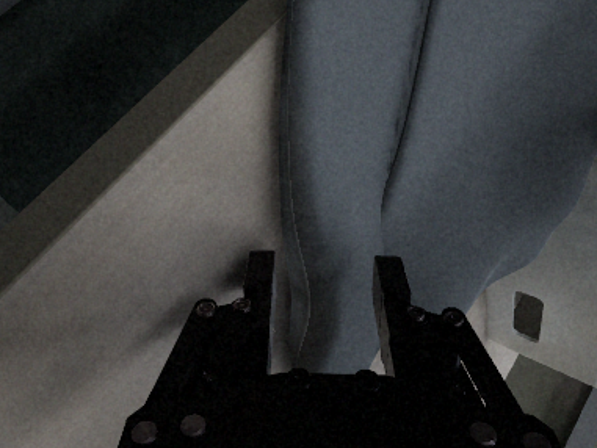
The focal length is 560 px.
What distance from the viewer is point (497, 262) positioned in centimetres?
29.0

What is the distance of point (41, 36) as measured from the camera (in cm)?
71.2

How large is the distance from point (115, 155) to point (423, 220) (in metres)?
0.14

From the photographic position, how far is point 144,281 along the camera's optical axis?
152mm

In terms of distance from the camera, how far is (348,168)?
0.19 metres

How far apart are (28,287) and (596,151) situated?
285mm

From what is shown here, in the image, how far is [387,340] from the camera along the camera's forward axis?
155mm

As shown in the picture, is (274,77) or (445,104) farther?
(445,104)

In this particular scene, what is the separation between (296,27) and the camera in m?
0.15

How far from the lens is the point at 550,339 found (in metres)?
0.45

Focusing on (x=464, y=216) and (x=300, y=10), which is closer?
(x=300, y=10)

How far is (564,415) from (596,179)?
1.51 metres

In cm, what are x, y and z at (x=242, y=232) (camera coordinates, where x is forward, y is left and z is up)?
(17.7, 1.8, -0.2)

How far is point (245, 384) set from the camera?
0.434ft

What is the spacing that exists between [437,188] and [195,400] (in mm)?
143

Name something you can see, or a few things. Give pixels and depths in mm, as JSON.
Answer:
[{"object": "folded grey sweatpants", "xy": [525, 43], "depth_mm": 258}]

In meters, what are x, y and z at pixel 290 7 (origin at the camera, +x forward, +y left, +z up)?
(0.147, 0.002, 0.059)

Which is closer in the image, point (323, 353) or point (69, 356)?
point (69, 356)
